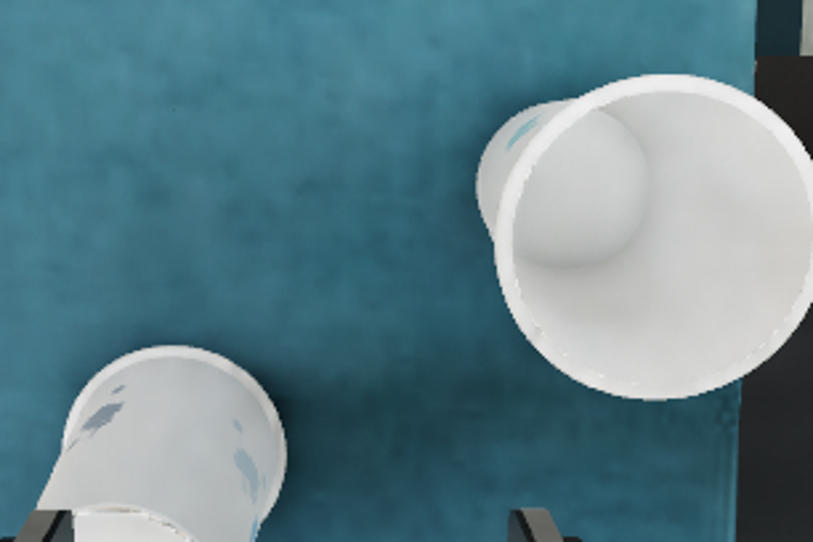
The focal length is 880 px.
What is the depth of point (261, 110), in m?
0.279
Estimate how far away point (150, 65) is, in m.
0.278
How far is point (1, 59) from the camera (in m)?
0.278
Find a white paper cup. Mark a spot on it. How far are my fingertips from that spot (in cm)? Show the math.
Where the fingertips would meet: pixel (291, 536), depth ≈ 17.8 cm
White paper cup: pixel (729, 216), depth ≈ 22.8 cm
Ahead = object depth − fingertip depth = 22.8 − 17.8 = 5.0 cm
Right of the fingertips ≈ 11.3 cm
Down from the fingertips ≈ -6.1 cm
Total distance = √(ahead² + right² + down²) = √(5.0² + 11.3² + (-6.1)²) = 13.8 cm
